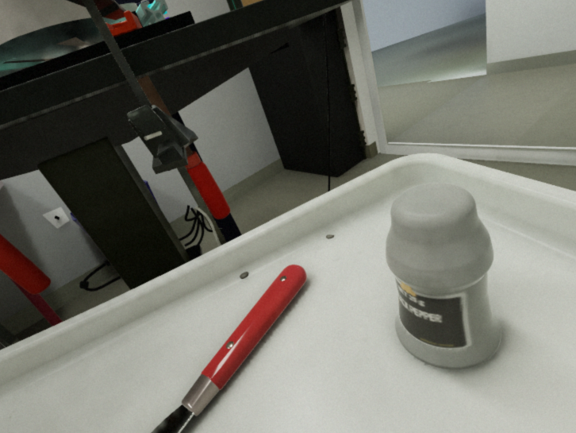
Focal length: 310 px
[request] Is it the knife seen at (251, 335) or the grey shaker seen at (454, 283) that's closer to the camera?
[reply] the grey shaker
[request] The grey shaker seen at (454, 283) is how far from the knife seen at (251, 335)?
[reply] 106 mm
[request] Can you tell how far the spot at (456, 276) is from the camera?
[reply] 106 mm
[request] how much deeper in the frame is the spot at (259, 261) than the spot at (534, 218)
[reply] 63 mm
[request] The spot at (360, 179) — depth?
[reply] 246 mm
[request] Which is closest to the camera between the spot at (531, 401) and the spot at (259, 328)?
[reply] the spot at (531, 401)
